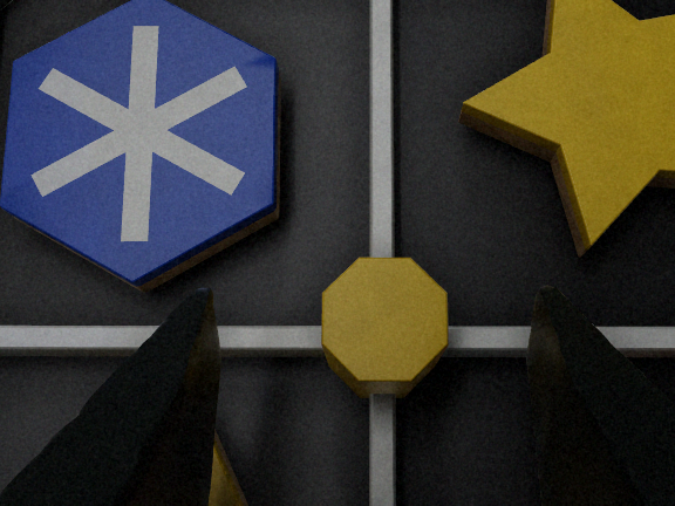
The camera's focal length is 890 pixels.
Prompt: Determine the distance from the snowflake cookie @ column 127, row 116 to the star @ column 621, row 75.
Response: 6.1 cm

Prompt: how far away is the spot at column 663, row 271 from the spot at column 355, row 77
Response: 4.7 cm

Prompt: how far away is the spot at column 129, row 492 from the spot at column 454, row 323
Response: 5.7 cm

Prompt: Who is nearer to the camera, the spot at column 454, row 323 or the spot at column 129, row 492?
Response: the spot at column 129, row 492

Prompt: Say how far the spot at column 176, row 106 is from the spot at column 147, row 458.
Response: 5.6 cm

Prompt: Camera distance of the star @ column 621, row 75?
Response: 10.9 cm

